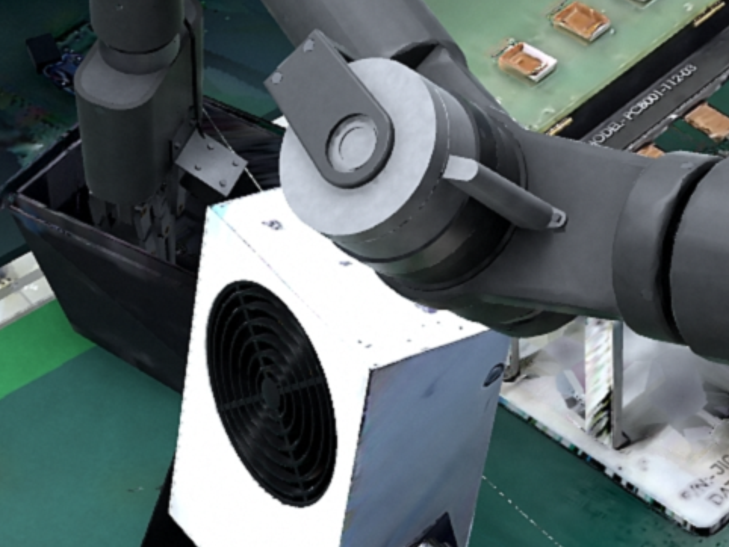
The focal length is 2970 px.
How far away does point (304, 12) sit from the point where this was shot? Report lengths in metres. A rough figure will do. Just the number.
1.3

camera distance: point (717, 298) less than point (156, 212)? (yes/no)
yes

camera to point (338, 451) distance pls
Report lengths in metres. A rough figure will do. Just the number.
1.4

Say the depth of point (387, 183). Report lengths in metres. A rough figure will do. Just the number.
1.1

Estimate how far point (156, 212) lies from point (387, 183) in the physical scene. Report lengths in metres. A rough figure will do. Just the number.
0.5

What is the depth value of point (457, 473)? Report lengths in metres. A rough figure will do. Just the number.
1.4

